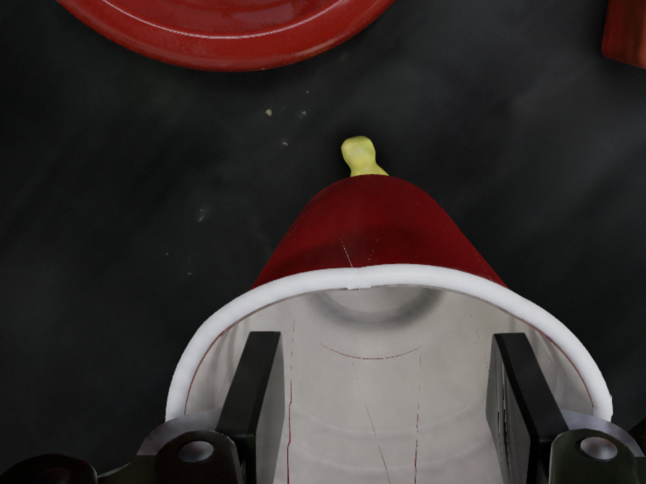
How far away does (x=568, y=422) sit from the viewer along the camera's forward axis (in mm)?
110

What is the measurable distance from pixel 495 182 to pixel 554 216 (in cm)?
3.6

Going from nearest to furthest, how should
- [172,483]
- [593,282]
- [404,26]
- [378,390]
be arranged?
[172,483], [378,390], [404,26], [593,282]

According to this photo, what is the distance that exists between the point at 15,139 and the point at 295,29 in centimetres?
15.6

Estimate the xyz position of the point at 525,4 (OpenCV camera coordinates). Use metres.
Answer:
(0.090, -0.106, 0.287)

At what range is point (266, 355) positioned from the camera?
5.04 inches

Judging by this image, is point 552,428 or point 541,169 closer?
point 552,428

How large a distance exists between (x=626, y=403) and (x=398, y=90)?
0.214 meters

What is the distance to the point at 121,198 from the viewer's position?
0.327 metres

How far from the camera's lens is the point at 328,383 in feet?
0.610

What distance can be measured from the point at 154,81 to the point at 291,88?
63 mm

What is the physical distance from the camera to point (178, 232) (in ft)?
1.089

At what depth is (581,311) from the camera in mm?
337

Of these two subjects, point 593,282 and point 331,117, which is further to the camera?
point 593,282

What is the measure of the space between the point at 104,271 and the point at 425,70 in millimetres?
188

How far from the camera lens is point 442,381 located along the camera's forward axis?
0.181 m

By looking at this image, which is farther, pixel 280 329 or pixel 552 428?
pixel 280 329

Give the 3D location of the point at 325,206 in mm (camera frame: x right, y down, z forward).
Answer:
(1, -9, 170)

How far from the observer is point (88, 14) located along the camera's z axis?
0.817 ft

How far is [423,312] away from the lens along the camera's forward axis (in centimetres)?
21.4

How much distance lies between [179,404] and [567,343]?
70 mm

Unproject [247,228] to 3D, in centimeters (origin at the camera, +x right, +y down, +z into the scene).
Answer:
(-3.7, -0.7, 33.0)

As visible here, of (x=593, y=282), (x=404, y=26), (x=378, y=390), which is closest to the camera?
(x=378, y=390)
